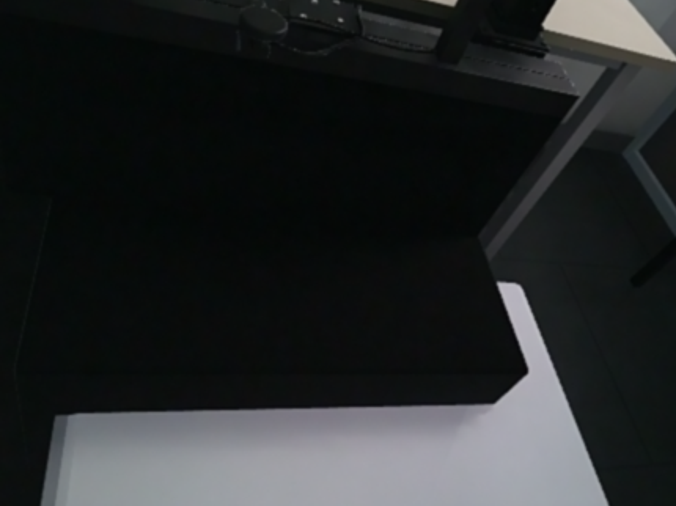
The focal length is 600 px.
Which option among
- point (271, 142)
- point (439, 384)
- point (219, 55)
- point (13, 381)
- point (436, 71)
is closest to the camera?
point (219, 55)

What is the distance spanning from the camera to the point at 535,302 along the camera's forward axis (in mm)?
1656

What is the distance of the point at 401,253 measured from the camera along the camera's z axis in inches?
40.32

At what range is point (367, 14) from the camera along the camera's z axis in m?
1.696

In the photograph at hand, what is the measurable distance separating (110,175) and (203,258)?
0.175 meters

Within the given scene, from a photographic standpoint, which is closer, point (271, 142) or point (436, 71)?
point (436, 71)

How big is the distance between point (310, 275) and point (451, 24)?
420mm

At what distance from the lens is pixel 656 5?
1798 millimetres

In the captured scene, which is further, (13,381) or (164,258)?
(13,381)

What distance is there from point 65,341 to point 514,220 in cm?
105.6

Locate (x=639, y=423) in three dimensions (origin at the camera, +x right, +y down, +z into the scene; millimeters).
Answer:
(756, 426, 1502)

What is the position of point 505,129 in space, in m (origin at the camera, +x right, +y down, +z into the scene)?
(0.256, -0.188, 0.897)

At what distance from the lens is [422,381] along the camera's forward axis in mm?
912

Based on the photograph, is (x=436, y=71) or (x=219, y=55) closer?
(x=219, y=55)

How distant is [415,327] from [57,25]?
0.626 m

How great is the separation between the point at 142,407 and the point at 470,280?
1.814 feet

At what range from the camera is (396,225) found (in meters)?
1.049

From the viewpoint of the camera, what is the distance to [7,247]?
1287mm

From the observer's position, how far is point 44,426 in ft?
2.771

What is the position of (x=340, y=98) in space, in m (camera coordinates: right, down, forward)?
(0.004, -0.211, 0.809)

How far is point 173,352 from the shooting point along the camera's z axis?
0.794 m

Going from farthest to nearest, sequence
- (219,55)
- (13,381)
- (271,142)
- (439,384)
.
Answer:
(13,381) → (439,384) → (271,142) → (219,55)

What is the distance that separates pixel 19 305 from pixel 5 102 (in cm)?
59.0
